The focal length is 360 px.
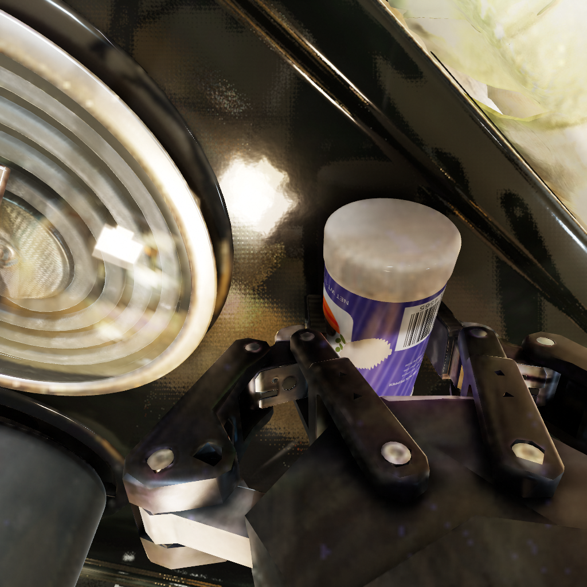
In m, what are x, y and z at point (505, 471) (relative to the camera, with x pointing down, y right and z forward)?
(0.034, 0.040, 0.068)

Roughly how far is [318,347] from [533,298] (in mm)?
125

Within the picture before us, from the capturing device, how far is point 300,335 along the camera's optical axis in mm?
123

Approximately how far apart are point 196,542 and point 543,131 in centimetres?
25.5

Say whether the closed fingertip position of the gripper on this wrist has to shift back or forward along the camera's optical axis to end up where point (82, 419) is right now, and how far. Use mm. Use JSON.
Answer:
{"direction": "forward", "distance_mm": 71}

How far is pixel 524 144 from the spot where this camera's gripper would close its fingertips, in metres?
0.173

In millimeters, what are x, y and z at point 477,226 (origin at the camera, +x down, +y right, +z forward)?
(-28, 76, 150)

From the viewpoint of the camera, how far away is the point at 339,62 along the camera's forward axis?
11.1 centimetres

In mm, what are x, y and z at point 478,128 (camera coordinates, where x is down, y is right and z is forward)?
(-56, 63, 123)

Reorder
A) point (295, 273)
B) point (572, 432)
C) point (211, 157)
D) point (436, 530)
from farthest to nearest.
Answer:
point (295, 273), point (211, 157), point (572, 432), point (436, 530)

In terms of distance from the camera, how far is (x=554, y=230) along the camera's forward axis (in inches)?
5.75

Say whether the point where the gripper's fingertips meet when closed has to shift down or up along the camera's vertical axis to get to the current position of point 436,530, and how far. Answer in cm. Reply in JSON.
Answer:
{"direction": "down", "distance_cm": 3.2}

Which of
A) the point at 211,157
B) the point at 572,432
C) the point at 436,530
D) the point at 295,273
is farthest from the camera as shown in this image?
the point at 295,273

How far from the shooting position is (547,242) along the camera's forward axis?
149mm

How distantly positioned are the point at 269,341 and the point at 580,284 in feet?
0.489

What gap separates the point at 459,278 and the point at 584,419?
0.257 feet

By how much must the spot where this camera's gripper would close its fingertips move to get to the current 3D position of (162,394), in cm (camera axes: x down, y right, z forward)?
(5.4, -11.6, 5.4)

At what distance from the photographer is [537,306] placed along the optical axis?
178mm

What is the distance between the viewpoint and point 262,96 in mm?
122

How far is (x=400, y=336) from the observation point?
0.126 m

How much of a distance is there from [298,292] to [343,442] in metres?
0.097

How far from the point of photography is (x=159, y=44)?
0.371 feet

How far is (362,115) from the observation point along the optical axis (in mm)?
123

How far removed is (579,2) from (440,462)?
0.193 metres

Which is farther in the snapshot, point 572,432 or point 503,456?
point 572,432

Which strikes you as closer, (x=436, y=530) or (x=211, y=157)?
(x=436, y=530)
